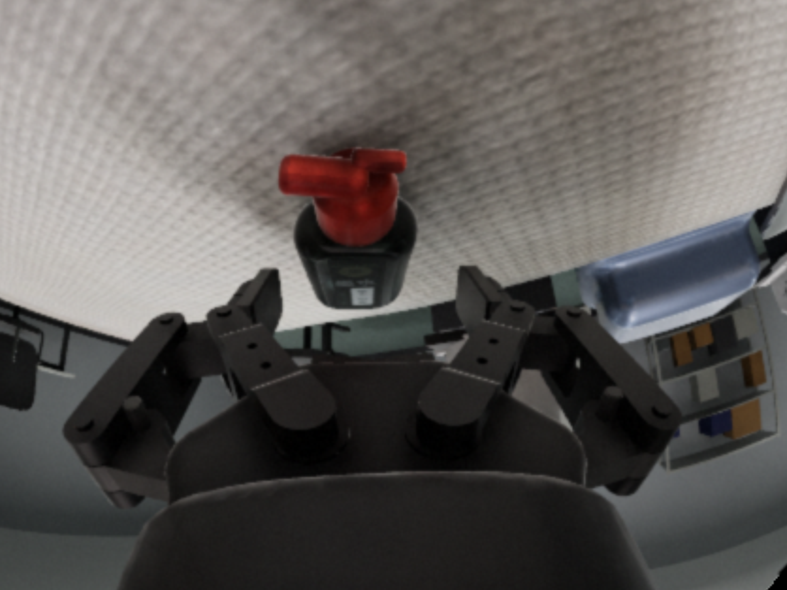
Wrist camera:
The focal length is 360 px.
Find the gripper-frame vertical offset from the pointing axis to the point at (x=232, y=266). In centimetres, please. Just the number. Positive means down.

1.3

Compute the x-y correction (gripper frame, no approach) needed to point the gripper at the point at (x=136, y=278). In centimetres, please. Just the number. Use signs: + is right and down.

(-17.0, 2.8)

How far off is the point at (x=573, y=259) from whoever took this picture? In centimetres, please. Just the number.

20.5

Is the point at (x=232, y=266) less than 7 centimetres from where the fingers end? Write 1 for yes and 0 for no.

0

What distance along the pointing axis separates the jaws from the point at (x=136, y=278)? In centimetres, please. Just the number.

6.9

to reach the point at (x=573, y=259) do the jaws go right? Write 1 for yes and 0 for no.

1

